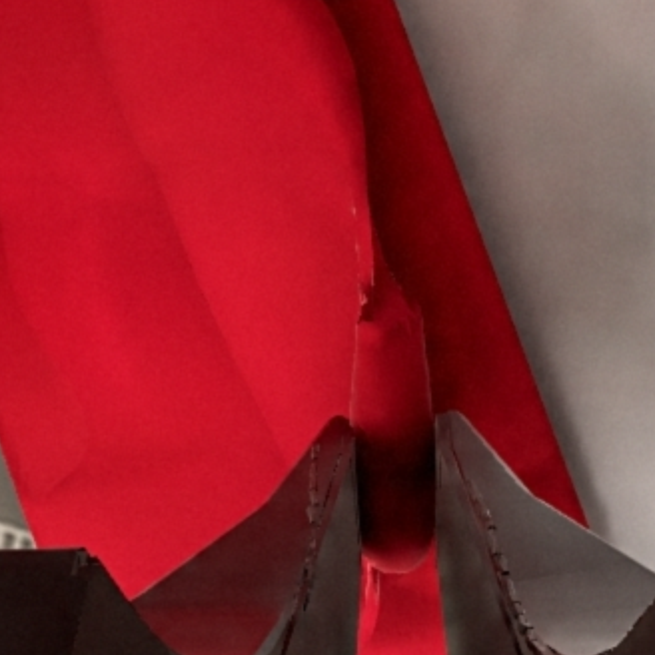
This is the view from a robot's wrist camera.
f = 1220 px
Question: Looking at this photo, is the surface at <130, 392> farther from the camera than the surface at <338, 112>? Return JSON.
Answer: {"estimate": true}

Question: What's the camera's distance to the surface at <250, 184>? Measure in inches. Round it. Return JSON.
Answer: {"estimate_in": 6}

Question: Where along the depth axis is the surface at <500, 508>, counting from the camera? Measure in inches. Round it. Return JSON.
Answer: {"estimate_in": 4}

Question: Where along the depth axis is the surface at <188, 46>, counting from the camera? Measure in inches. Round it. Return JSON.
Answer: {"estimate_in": 6}

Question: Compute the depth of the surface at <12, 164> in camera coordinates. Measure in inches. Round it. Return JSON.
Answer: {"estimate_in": 7}

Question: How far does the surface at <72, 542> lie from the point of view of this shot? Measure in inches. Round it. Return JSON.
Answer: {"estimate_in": 7}

